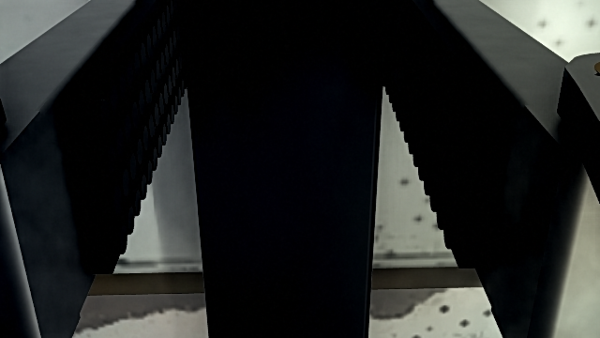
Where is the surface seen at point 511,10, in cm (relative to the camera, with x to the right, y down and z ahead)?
(4.7, -3.5, 14.7)

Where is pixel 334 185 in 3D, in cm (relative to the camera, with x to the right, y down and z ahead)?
(0.7, 0.3, 12.5)

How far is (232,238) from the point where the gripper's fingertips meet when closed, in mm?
46

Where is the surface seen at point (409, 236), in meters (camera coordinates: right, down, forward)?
(0.029, 0.018, 0.174)

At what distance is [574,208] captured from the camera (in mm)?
49

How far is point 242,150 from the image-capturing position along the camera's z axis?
0.121 metres

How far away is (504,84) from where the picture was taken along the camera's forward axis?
6.1cm

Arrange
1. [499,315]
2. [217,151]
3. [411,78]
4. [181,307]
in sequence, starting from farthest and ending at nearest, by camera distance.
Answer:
[181,307], [217,151], [411,78], [499,315]

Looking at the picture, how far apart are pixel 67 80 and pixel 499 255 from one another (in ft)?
0.146

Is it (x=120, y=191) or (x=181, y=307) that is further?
(x=181, y=307)

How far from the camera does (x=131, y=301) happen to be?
183 millimetres

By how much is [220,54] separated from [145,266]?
0.084 meters

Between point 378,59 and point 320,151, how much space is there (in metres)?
0.020

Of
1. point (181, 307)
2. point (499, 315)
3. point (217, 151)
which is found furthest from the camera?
point (181, 307)

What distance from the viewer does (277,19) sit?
0.361 feet

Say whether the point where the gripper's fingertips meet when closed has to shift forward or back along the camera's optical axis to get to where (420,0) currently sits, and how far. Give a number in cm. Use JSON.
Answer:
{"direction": "back", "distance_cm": 3.4}

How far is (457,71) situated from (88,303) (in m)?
0.144

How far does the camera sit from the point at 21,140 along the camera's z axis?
5.1 centimetres

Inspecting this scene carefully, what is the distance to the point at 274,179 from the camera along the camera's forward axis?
0.124 m

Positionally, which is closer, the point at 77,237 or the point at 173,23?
the point at 77,237

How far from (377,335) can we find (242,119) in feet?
0.320

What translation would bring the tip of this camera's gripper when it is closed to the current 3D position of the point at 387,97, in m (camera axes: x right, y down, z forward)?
(0.024, 0.013, 0.027)

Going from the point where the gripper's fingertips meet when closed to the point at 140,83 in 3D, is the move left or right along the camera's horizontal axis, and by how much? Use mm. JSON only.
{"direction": "left", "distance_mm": 17}

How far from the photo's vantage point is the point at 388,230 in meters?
0.173

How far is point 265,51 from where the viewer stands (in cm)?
11.3

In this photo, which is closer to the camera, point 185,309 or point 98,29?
point 98,29

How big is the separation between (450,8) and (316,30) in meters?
0.030
